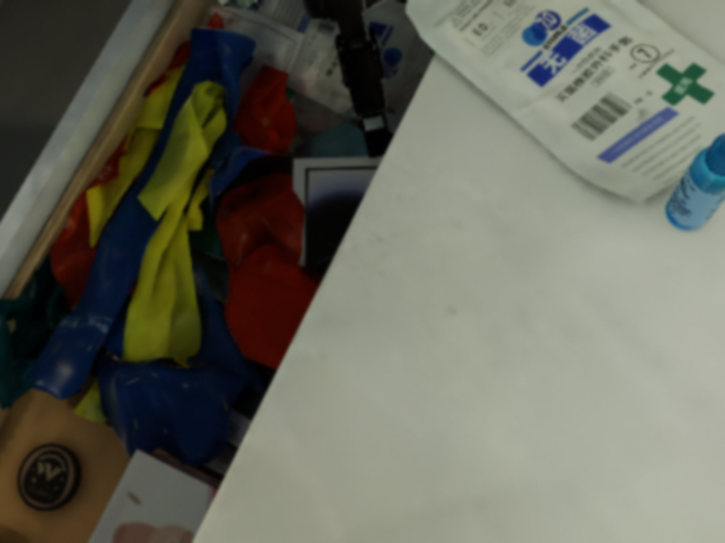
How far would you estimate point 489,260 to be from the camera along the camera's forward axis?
23.00 inches

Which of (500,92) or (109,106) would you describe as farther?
(109,106)

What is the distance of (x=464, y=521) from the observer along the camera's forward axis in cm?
53.5

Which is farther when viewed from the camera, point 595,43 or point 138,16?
point 138,16

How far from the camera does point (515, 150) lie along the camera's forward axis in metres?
0.607

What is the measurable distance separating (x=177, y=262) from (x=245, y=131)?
5.56 inches

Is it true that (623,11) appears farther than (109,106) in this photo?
No

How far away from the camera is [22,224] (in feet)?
2.439

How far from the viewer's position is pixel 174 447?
712mm

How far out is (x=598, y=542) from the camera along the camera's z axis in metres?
0.520

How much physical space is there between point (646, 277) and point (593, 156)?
0.096m

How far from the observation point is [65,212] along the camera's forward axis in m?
0.770

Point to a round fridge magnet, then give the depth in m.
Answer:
[43,479], 0.773 m

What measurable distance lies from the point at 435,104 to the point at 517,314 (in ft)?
0.580

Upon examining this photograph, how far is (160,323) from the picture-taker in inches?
28.59

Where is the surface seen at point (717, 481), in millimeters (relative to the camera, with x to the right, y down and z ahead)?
(230, 136, 522)

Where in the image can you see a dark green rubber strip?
[43,309]

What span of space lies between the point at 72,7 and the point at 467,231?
1.547 meters

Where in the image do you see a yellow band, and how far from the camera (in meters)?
[155, 301], 0.735 meters

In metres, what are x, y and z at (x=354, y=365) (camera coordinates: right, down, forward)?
(-0.006, 0.066, 0.574)
